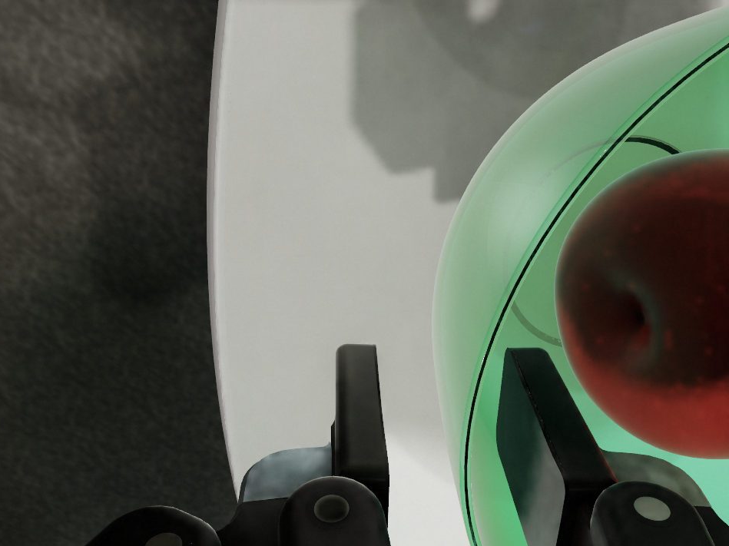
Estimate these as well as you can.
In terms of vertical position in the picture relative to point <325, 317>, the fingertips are further down.
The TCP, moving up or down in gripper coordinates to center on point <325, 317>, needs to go 2.1 centimeters down.
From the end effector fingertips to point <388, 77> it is 8.6 centimeters.
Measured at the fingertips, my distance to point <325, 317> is 7.6 centimeters.
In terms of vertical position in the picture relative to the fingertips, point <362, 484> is further down.
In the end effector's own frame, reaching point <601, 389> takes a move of 4.8 centimeters right, 2.7 centimeters down and 4.2 centimeters forward.
